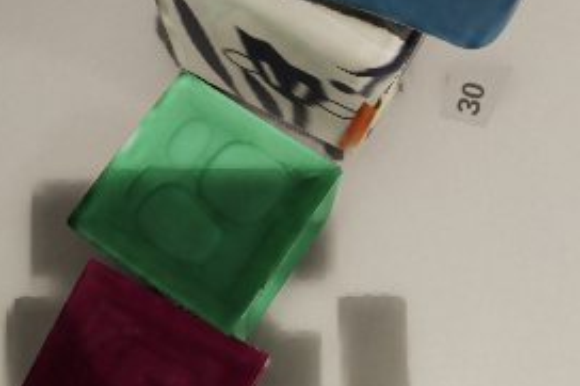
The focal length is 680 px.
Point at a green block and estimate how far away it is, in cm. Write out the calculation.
Position in the image: (212, 171)
Edges: (152, 285), (264, 121)
Span in pixels = sqrt((264 - 152)^2 + (285 - 121)^2) = 199 px
Actual span ≈ 5.3 cm
Depth = focal length * actual span / span in pixels = 680 * 5.3 / 199 = 18.1 cm
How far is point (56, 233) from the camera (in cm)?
22.9
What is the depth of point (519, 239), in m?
0.233
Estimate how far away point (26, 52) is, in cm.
24.5
